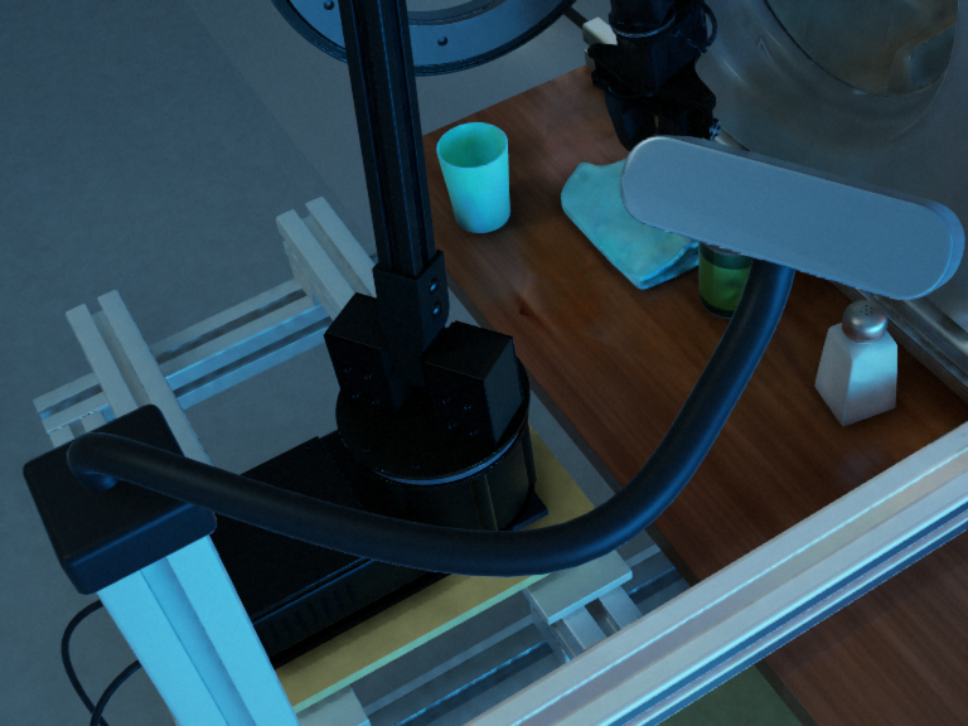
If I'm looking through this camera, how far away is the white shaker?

0.77 meters

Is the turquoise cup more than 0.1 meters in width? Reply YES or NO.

NO

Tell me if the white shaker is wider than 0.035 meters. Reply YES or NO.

YES

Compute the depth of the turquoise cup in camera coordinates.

0.95 meters

